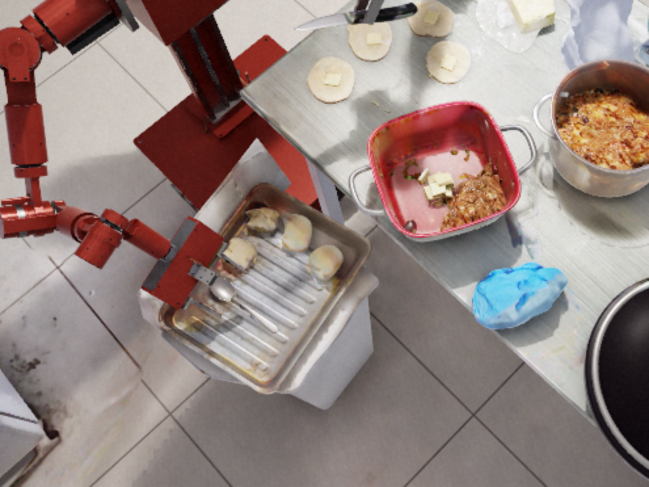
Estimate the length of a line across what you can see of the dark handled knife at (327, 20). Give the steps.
Real span ≈ 11.3 cm
Endpoints: (301, 23), (364, 16)
Span in pixels = √((364 - 301)² + (23 - 16)²) = 63 px
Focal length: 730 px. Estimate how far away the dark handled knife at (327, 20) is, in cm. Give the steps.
Distance = focal length × real span / span in pixels = 730 × 11.3 / 63 = 130.9 cm
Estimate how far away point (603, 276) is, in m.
1.330
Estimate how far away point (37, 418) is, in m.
2.227
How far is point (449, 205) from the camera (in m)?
1.383
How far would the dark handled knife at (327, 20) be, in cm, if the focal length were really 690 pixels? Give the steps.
Distance = focal length × real span / span in pixels = 690 × 11.3 / 63 = 123.8 cm
